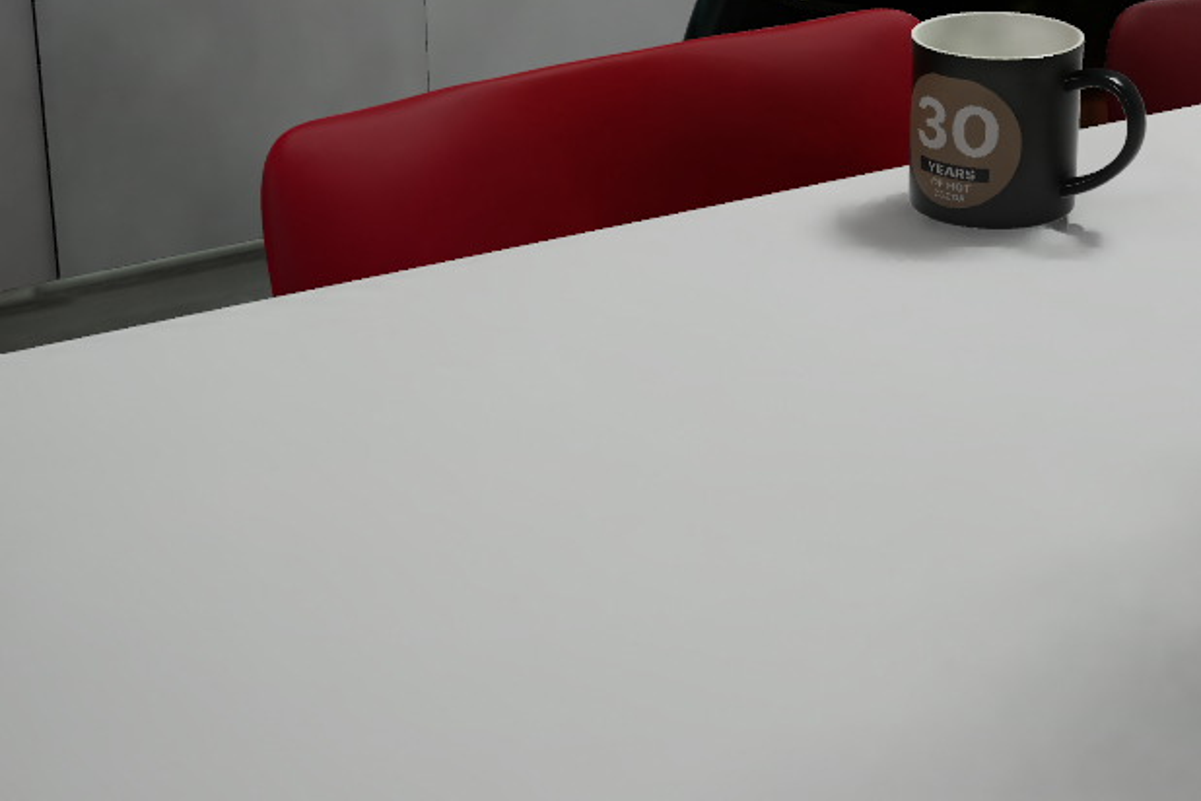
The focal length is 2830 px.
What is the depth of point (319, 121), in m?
1.50
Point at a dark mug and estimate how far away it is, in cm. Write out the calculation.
Location: (992, 70)
Edges: (909, 119), (1146, 122)
Apparent span = sqrt((1146 - 909)^2 + (122 - 119)^2) = 237 px
True span ≈ 12.1 cm
Depth = focal length * true span / apparent span = 2830 * 12.1 / 237 = 144.5 cm
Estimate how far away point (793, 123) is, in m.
1.67
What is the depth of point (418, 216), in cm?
151.9
